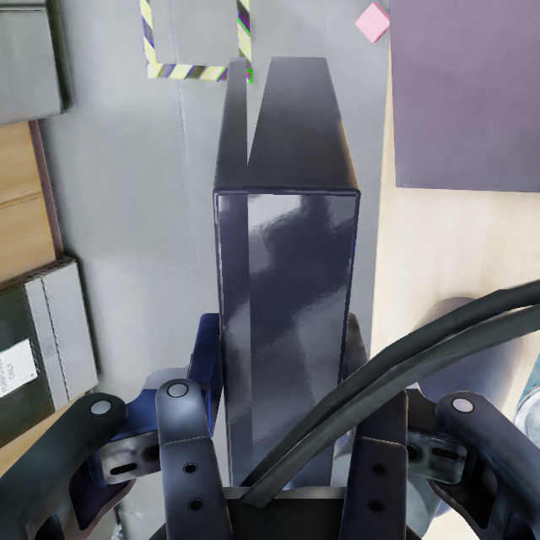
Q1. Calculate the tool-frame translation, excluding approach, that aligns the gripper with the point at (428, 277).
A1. Right: 14.1 cm; down: 11.9 cm

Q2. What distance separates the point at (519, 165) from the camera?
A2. 38.0 cm

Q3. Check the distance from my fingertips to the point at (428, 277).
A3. 32.8 cm

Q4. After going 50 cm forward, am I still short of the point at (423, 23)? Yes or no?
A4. No

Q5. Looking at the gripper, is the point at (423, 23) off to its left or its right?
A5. Right

